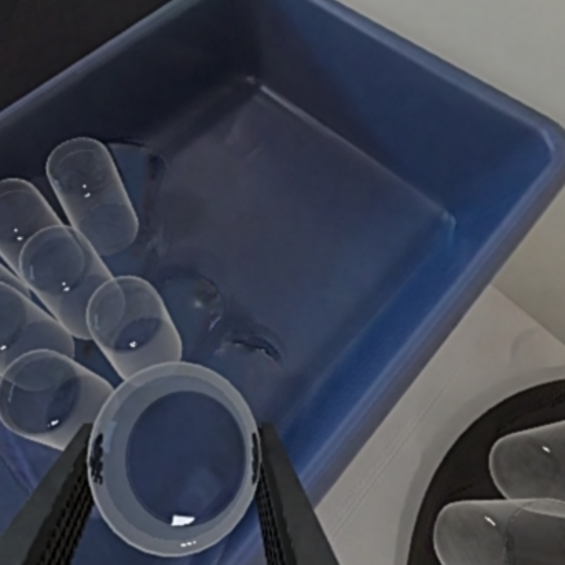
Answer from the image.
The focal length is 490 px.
From the lens, the spot at column 377, row 260 is about 50.5 cm away.
The photo places the spot at column 257, row 309 at a depth of 47.3 cm.
The spot at column 237, row 96 is at a depth of 56.1 cm.
The camera is separated from the spot at column 191, row 136 by 53.4 cm.
In the depth comparison of the spot at column 245, row 249 and the spot at column 79, row 19, the closer one is the spot at column 245, row 249.
Seen from the camera, the spot at column 385, row 231 lies at a depth of 51.7 cm.
